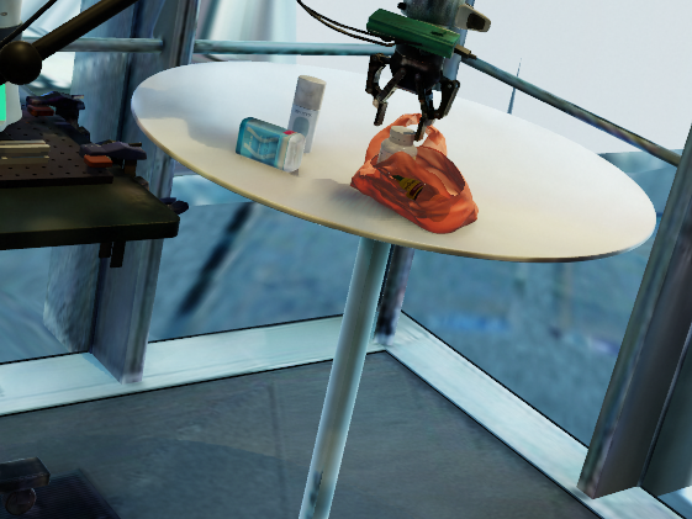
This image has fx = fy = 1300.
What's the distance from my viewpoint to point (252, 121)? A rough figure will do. approximately 2.0 metres
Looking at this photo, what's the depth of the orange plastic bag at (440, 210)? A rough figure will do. approximately 1.8 metres
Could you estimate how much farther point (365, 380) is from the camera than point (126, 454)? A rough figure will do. approximately 0.6 metres
